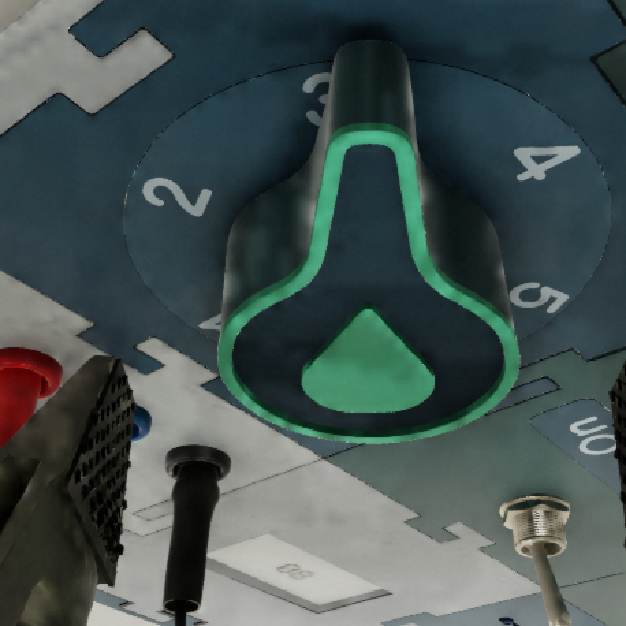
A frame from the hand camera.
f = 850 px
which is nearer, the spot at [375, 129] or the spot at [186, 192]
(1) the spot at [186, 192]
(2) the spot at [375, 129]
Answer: (2) the spot at [375, 129]
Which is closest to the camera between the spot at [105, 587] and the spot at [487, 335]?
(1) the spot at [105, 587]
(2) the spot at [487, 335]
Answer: (2) the spot at [487, 335]
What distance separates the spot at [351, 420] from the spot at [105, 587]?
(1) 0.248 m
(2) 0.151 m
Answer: (2) 0.151 m
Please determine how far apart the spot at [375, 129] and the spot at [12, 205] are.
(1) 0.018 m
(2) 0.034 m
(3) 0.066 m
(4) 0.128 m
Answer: (3) 0.066 m
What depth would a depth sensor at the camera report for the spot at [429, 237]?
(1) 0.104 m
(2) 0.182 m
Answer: (1) 0.104 m
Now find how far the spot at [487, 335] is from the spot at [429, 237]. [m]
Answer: 0.018 m.
